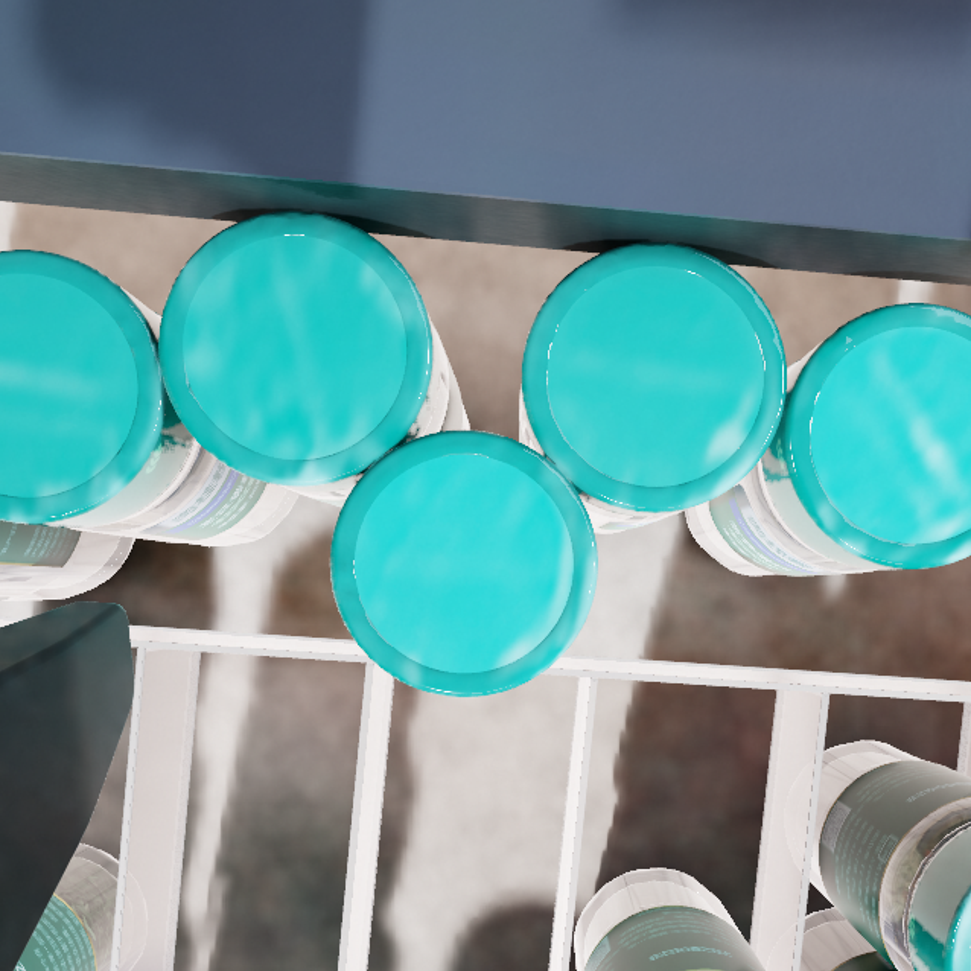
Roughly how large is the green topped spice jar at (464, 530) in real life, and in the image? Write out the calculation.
Actual size: about 4.1 cm
Edges: (464, 429), (464, 697)
Apparent size = 697 - 429 = 268 px
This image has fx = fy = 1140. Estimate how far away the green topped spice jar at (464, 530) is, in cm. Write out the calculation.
Distance = focal length * actual size / apparent size = 1140 * 4.1 / 268 = 17.4 cm
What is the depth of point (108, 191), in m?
0.170
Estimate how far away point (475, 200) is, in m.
0.162
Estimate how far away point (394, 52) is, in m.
0.157
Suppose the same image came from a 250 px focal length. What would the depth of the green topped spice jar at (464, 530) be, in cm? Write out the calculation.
Distance = focal length * actual size / apparent size = 250 * 4.1 / 268 = 3.8 cm
